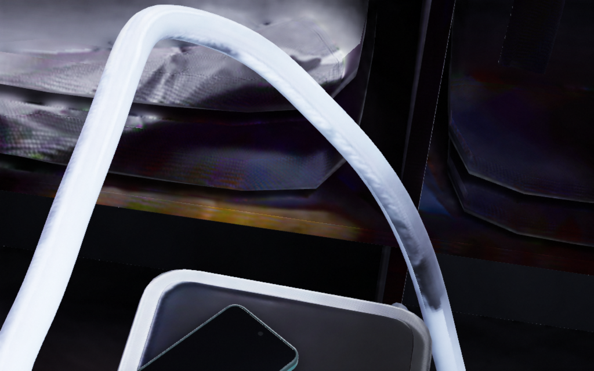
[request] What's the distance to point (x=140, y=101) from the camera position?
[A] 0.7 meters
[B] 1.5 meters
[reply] B
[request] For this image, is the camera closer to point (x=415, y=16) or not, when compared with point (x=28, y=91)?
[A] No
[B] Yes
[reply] A
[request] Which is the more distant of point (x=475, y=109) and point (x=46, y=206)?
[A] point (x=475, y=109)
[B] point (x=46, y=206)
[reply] B
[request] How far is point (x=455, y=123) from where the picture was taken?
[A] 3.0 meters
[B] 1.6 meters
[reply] B
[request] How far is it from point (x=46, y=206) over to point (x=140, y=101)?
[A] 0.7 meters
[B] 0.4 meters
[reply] A
